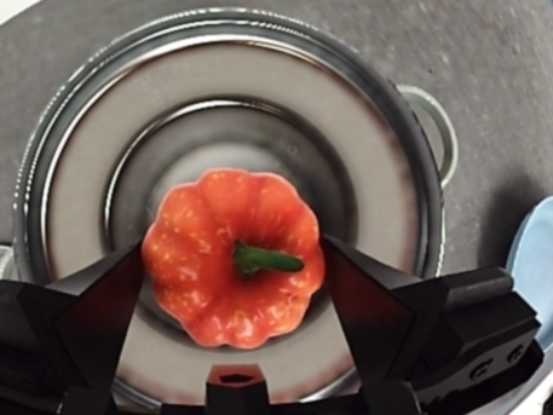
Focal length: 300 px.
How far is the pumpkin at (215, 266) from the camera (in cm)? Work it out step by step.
True span ≈ 7.0 cm
Edge pixels: (155, 297), (315, 217)
Span in pixels = sqrt((315 - 155)^2 + (297 - 217)^2) = 179 px
Distance = focal length * true span / span in pixels = 300 * 7.0 / 179 = 11.7 cm
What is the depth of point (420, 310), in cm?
6.2
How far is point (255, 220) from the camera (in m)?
0.11
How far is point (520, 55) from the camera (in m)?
0.30
